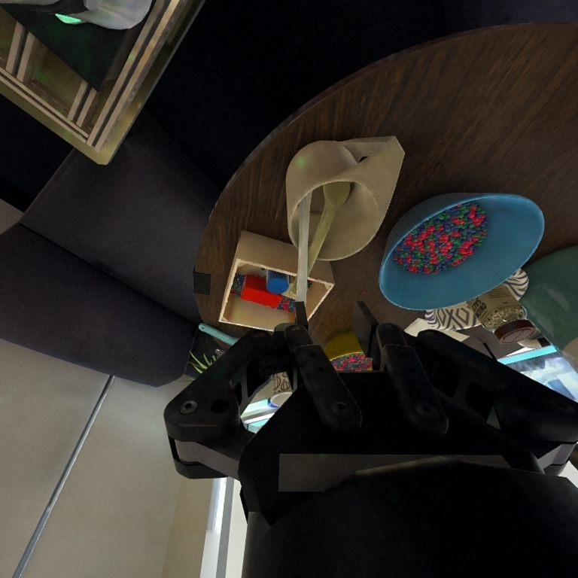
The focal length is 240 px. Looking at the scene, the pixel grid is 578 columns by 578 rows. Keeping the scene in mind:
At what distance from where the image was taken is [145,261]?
115.4 cm

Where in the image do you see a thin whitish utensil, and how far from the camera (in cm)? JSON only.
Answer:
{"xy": [302, 269], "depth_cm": 20.5}

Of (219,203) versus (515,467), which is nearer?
(515,467)

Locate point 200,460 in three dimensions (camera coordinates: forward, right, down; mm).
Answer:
(78, -29, 55)

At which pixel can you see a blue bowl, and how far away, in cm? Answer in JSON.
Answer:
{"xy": [506, 238], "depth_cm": 29.8}

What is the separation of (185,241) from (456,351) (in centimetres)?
115.5

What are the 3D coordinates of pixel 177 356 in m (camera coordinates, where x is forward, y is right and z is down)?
(1.352, -0.628, 0.378)

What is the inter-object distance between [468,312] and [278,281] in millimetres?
371

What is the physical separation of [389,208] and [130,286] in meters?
1.355

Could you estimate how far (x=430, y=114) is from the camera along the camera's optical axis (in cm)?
23.5

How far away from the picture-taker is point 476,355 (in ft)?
0.338

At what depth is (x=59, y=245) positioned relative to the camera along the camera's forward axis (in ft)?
3.509

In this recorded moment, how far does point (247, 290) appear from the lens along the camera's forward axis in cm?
35.1

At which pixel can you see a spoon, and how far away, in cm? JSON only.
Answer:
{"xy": [342, 189], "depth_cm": 26.1}

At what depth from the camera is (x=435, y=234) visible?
32.0 centimetres

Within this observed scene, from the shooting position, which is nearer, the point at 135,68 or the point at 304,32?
the point at 135,68

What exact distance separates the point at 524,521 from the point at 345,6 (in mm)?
1339

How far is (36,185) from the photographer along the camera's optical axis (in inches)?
49.63

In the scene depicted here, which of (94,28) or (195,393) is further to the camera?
(94,28)

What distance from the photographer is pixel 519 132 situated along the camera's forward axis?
24.9 centimetres
